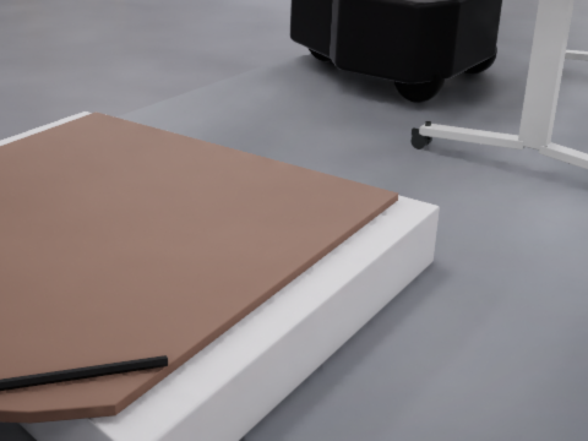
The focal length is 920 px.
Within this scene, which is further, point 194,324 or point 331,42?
point 331,42

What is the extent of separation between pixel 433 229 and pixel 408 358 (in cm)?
33.9

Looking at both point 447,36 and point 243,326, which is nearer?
point 243,326

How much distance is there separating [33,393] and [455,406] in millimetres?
614

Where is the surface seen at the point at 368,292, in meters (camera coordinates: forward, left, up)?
(1.550, -0.125, -0.121)

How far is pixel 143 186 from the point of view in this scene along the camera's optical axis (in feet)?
5.659

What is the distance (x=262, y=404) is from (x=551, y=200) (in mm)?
1064

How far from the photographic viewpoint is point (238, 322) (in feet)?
4.397

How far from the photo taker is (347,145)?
237.8cm

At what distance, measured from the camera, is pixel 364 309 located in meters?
1.555

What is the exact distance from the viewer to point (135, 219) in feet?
5.228

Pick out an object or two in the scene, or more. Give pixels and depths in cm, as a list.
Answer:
- white box (305, 309): 138.2 cm

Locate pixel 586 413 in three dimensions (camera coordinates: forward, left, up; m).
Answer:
(1.376, -0.439, -0.290)

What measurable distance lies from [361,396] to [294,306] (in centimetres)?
17.0

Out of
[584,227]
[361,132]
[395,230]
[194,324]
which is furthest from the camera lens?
[361,132]

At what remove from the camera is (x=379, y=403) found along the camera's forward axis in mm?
1378

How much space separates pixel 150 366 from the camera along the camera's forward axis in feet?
3.890

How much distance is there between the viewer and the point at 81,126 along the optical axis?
200.6cm
